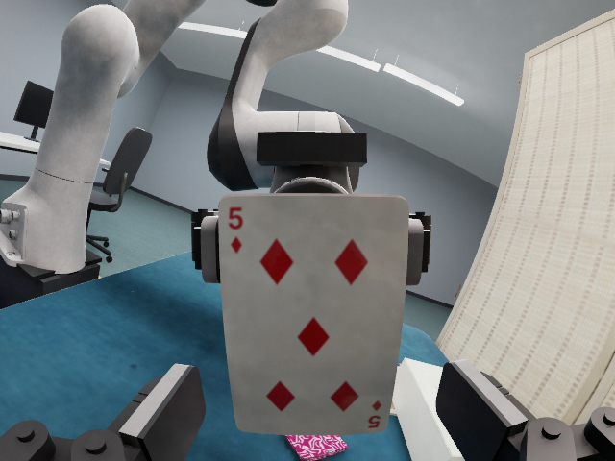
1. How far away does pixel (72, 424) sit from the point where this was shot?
13.4 centimetres.
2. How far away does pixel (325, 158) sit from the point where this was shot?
22.7 centimetres.
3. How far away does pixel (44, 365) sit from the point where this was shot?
16.7 centimetres.
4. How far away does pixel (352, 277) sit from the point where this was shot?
8.4 centimetres.
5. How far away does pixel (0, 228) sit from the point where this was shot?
29.0 centimetres.
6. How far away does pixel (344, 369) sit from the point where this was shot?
8.6 centimetres.
